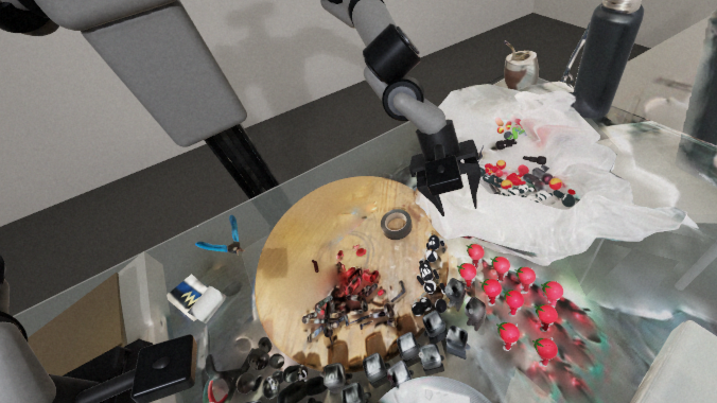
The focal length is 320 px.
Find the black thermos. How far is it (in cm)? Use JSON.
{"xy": [595, 94], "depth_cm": 73.3}
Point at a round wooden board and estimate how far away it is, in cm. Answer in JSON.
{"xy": [321, 217], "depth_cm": 67.1}
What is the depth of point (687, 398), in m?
0.355
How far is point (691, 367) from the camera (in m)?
0.374
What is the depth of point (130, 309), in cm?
54.2
